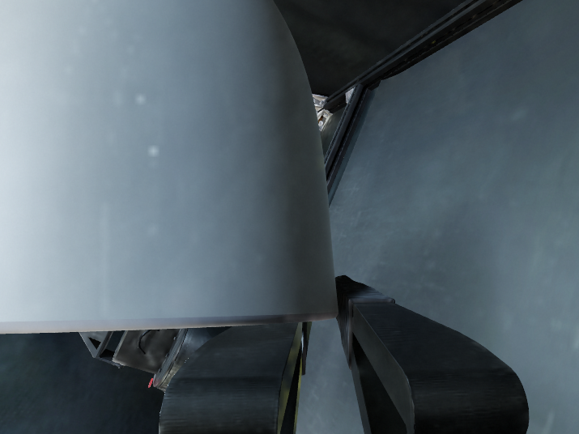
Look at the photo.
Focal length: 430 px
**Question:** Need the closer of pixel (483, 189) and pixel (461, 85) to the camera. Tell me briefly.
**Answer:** Going with pixel (483, 189).

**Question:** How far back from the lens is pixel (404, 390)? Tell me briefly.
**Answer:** Somewhere near 7.0 centimetres.

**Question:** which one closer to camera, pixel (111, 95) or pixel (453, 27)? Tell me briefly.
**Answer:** Pixel (111, 95) is in front.

